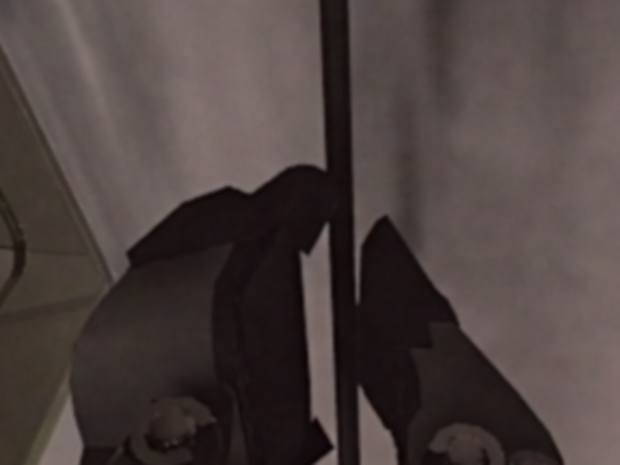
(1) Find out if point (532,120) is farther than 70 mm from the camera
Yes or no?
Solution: yes
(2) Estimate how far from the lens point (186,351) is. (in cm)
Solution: about 8.3 cm
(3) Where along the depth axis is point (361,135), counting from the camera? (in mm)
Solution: about 175 mm
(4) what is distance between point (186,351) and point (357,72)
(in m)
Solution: about 0.102 m
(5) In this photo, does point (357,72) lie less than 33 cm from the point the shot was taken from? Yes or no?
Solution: yes
